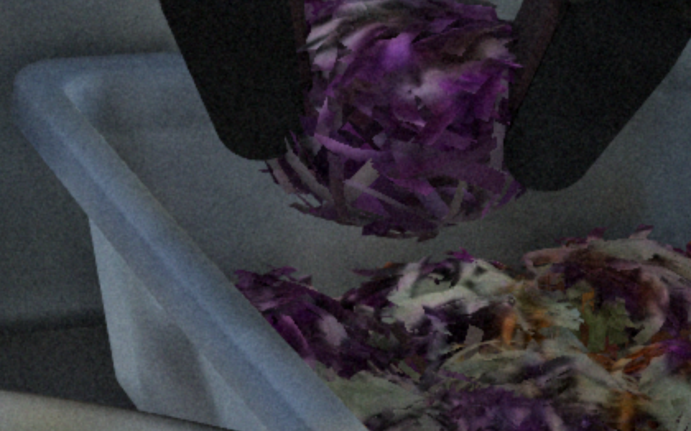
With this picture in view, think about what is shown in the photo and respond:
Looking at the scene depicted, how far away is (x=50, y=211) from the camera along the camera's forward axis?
2.842 feet

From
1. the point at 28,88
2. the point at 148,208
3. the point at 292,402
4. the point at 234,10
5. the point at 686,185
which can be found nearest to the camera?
the point at 234,10

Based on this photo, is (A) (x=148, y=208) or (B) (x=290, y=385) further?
(A) (x=148, y=208)

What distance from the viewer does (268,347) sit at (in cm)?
66.4

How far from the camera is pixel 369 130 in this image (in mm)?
559

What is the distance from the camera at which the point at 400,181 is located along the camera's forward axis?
565mm

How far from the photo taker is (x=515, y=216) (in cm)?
91.5

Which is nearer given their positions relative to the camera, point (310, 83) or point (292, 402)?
point (310, 83)

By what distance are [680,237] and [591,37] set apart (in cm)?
38.4

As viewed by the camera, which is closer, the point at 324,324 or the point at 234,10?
the point at 234,10

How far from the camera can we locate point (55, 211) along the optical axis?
86.7 cm

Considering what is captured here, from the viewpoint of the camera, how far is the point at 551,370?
0.798 metres

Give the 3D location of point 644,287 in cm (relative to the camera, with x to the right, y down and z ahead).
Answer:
(10.3, 2.5, 86.7)

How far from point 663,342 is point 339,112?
303 mm

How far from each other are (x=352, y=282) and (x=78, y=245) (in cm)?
9.9

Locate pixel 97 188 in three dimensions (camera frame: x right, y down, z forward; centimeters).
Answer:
(-7.4, -0.8, 74.8)

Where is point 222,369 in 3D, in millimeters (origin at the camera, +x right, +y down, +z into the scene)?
(-33, 41, 675)

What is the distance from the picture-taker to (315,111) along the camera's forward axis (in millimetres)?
566

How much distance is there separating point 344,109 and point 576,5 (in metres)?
0.057

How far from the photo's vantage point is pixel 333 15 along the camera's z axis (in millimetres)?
576

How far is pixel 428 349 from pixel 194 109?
0.372 ft

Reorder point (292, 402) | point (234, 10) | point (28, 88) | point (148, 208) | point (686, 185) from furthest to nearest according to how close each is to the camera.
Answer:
1. point (686, 185)
2. point (28, 88)
3. point (148, 208)
4. point (292, 402)
5. point (234, 10)

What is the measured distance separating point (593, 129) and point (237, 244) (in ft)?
1.019
